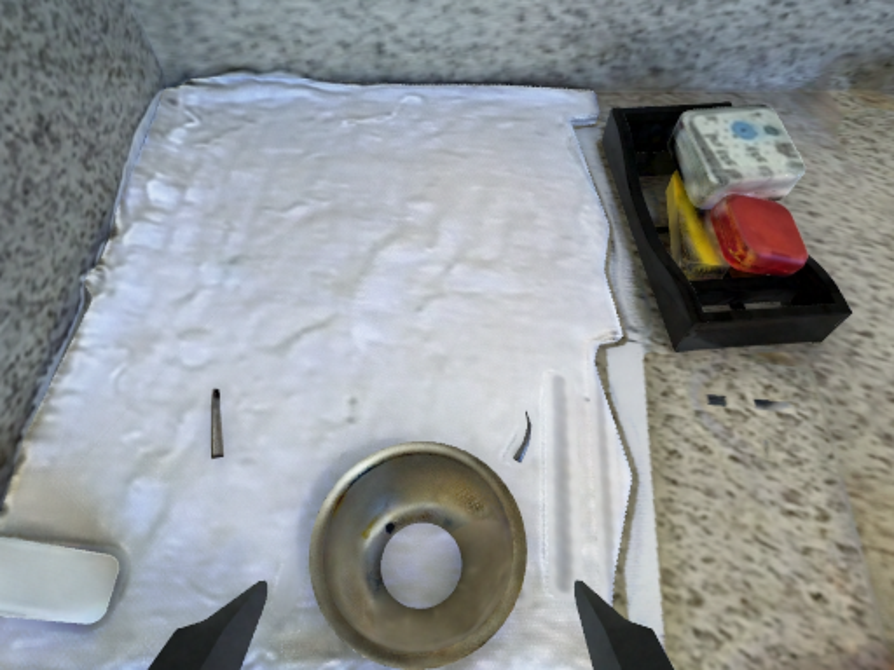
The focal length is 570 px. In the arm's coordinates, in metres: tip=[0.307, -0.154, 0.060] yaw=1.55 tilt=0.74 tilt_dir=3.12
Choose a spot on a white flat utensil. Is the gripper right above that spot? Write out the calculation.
White flat utensil: pixel (23, 585)
Where the gripper would land: (426, 594)
Offset right in the picture ≈ -0.154 m
Offset up in the picture ≈ -0.001 m
Picture right, in the arm's axes = (cos(yaw), sin(yaw)) = (cos(1.55), sin(1.55)) = (0.021, 1.000)
Picture up, in the arm's axes = (-sin(yaw), cos(yaw)) = (-1.000, 0.021)
Move = offset right × picture right + offset up × picture up = -0.154 × (0.021, 1.000) + (-0.001) × (-1.000, 0.021) = (-0.002, -0.154) m
Target = tip + move = (0.307, -0.154) + (-0.002, -0.154) = (0.305, -0.308) m
Distance to move = √((-0.002)² + (-0.154)²) = 0.154 m
Lined up (within 0.02 m)? 0.154 ≥ 0.02, so no
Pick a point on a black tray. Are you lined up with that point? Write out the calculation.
Black tray: pixel (825, 302)
Where the gripper would land: (426, 594)
Offset right in the picture ≈ 0.211 m
Offset up in the picture ≈ 0.142 m
Picture right, in the arm's axes = (cos(yaw), sin(yaw)) = (cos(1.55), sin(1.55)) = (0.021, 1.000)
Picture up, in the arm's axes = (-sin(yaw), cos(yaw)) = (-1.000, 0.021)
Move = offset right × picture right + offset up × picture up = 0.211 × (0.021, 1.000) + 0.142 × (-1.000, 0.021) = (-0.138, 0.214) m
Target = tip + move = (0.307, -0.154) + (-0.138, 0.214) = (0.169, 0.060) m
Distance to move = √((-0.138)² + 0.214²) = 0.255 m
Lined up (within 0.02 m)? 0.255 ≥ 0.02, so no
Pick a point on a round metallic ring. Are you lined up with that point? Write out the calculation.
Round metallic ring: pixel (474, 512)
Where the gripper would land: (426, 594)
Offset right in the picture ≈ 0.020 m
Offset up in the picture ≈ 0.031 m
Picture right, in the arm's axes = (cos(yaw), sin(yaw)) = (cos(1.55), sin(1.55)) = (0.021, 1.000)
Picture up, in the arm's axes = (-sin(yaw), cos(yaw)) = (-1.000, 0.021)
Move = offset right × picture right + offset up × picture up = 0.020 × (0.021, 1.000) + 0.031 × (-1.000, 0.021) = (-0.031, 0.021) m
Target = tip + move = (0.307, -0.154) + (-0.031, 0.021) = (0.276, -0.133) m
Distance to move = √((-0.031)² + 0.021²) = 0.037 m
Lined up (within 0.02 m)? 0.037 ≥ 0.02, so no
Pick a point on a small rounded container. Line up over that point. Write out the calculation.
Small rounded container: pixel (723, 150)
Where the gripper would land: (426, 594)
Offset right in the picture ≈ 0.170 m
Offset up in the picture ≈ 0.235 m
Picture right, in the arm's axes = (cos(yaw), sin(yaw)) = (cos(1.55), sin(1.55)) = (0.021, 1.000)
Picture up, in the arm's axes = (-sin(yaw), cos(yaw)) = (-1.000, 0.021)
Move = offset right × picture right + offset up × picture up = 0.170 × (0.021, 1.000) + 0.235 × (-1.000, 0.021) = (-0.231, 0.175) m
Target = tip + move = (0.307, -0.154) + (-0.231, 0.175) = (0.076, 0.021) m
Distance to move = √((-0.231)² + 0.175²) = 0.290 m
Lined up to begin with (within 0.02 m)? 0.290 ≥ 0.02, so no
